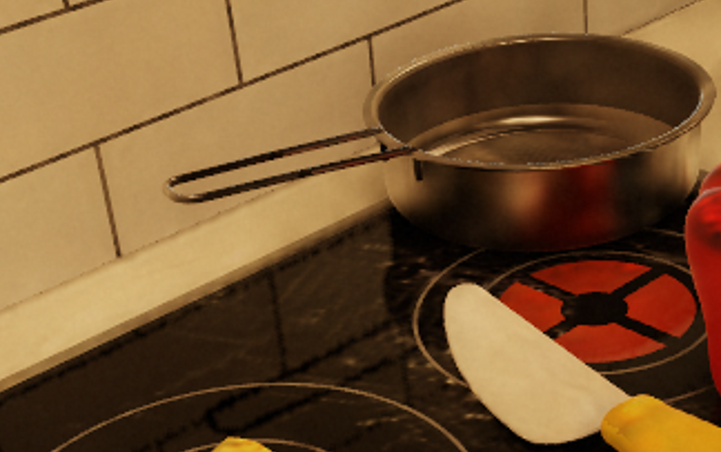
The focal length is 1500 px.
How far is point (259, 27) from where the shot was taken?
445 mm

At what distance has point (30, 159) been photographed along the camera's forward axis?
0.408 m

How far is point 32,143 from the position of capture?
407mm

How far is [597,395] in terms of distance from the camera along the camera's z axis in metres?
0.328

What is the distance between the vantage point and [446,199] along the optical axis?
39.9 centimetres

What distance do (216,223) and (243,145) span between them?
0.025m

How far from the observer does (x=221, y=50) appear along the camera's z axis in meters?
0.439

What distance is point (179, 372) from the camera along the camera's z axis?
36.7cm

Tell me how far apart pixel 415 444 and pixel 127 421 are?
0.226 feet

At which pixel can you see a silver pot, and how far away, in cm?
(521, 114), 47.4 cm

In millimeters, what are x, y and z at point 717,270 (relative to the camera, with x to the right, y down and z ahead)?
(72, 9, 301)

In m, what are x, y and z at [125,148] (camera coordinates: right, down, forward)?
(-0.065, -0.021, 0.427)

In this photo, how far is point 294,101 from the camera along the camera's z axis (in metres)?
0.462
